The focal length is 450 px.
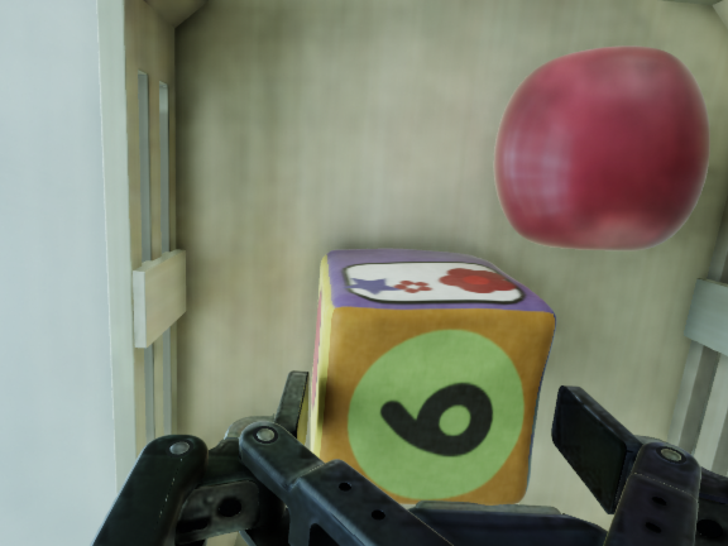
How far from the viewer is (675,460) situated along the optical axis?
0.11m

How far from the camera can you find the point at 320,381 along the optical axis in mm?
152

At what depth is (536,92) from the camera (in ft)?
0.53

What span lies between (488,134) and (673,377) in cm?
16.4

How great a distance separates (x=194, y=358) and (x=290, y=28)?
0.528 feet

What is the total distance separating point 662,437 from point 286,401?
9.05 inches

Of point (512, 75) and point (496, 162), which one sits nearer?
point (496, 162)

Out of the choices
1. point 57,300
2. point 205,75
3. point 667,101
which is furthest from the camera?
point 57,300

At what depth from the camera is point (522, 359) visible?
150 millimetres

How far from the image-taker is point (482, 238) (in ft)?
0.72

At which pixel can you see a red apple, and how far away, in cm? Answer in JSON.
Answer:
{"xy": [645, 161], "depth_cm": 14.4}

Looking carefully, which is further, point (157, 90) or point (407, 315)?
point (157, 90)

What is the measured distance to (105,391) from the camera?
231 mm

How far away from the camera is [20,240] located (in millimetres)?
212

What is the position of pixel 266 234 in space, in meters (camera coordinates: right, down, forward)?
(-0.047, -0.018, 0.213)

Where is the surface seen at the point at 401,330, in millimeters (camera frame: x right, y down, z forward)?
(12, 18, 144)

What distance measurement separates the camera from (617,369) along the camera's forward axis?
241 mm

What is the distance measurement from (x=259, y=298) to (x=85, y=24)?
14.3 cm
